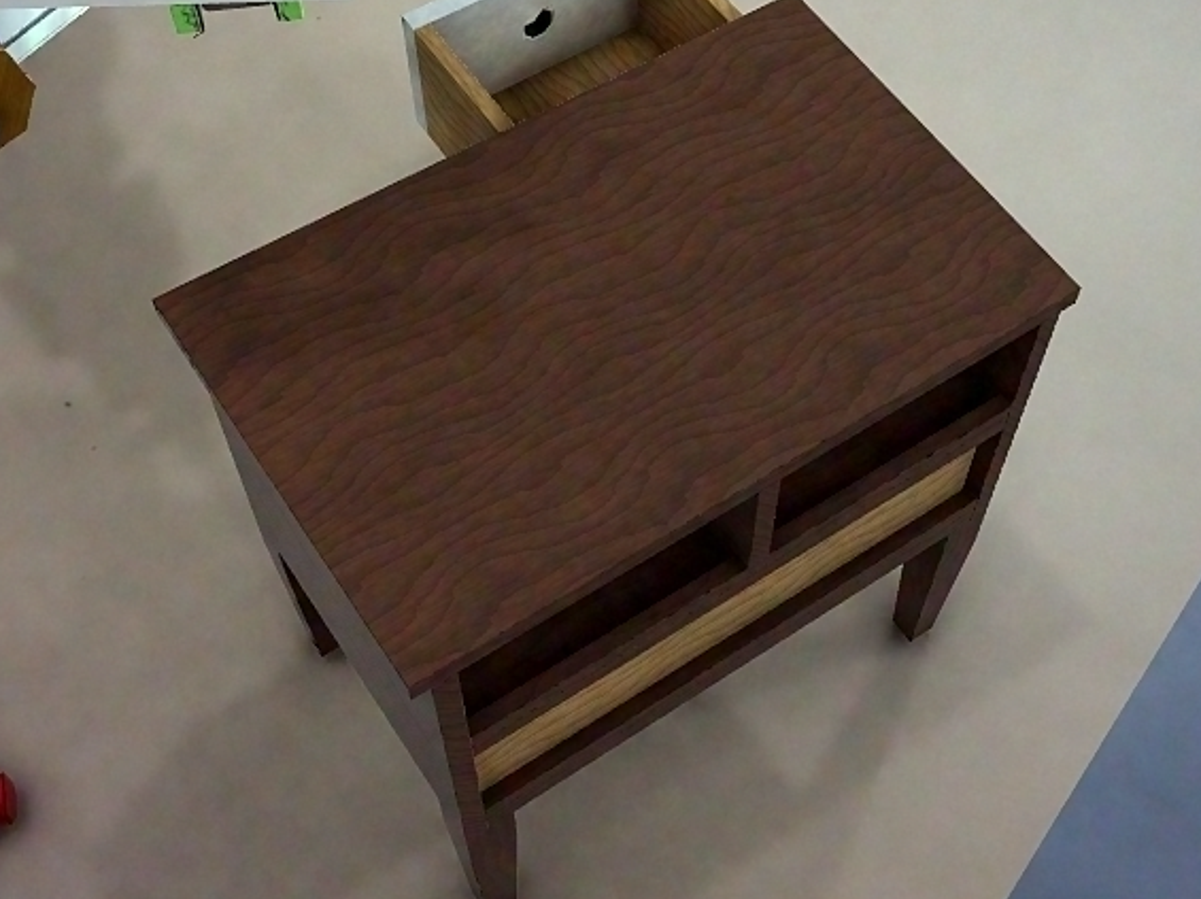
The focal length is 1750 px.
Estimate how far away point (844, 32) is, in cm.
89.8
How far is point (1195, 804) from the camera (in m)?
1.640
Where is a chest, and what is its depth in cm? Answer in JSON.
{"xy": [745, 383], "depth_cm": 50.0}
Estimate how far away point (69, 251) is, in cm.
79.7
